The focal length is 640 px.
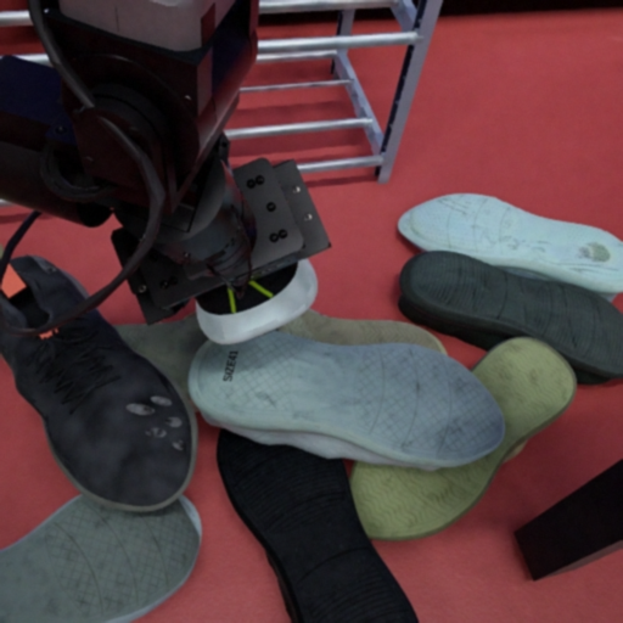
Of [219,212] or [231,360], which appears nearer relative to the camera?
[219,212]

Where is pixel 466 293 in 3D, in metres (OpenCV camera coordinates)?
(0.159, -0.018, 0.655)

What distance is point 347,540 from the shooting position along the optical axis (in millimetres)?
508

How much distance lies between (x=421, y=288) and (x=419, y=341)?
62mm

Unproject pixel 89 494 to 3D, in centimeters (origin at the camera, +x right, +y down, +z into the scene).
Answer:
(-17.1, 14.1, 49.1)

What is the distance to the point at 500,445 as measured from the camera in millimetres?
558

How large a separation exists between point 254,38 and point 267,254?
0.500 ft

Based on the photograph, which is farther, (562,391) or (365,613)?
(562,391)

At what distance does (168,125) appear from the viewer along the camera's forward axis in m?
0.24

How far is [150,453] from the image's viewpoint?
48.9cm

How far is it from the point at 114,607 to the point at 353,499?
0.20 meters

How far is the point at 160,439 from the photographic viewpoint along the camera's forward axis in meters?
0.49

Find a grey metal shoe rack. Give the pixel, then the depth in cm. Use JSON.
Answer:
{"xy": [383, 146], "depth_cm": 76.9}

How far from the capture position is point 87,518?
1.594 ft

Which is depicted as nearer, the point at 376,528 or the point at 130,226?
the point at 130,226

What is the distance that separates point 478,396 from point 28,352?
373 mm

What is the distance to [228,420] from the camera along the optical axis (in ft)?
1.66

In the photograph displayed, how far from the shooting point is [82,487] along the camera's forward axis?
1.620 feet
